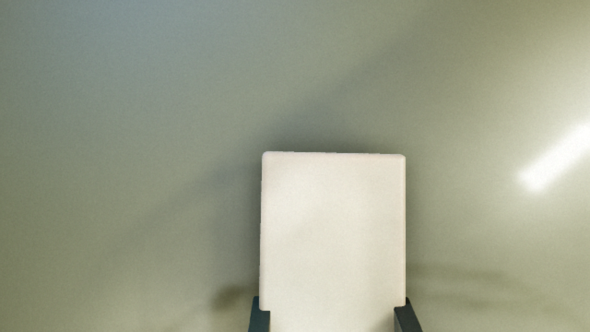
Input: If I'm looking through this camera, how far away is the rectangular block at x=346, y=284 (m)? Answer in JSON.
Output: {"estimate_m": 0.131}
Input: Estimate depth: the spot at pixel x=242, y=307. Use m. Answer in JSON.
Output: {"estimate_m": 0.157}
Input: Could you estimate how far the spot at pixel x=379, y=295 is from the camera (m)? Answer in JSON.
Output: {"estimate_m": 0.131}
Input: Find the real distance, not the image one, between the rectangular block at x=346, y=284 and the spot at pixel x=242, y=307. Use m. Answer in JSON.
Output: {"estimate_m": 0.051}
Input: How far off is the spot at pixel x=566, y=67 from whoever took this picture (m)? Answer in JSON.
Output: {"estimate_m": 0.167}
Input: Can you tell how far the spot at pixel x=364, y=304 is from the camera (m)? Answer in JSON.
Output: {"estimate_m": 0.131}
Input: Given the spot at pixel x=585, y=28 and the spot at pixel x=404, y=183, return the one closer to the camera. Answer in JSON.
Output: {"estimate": "spot at pixel x=404, y=183"}
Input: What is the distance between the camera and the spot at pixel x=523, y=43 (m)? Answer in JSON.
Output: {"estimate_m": 0.167}
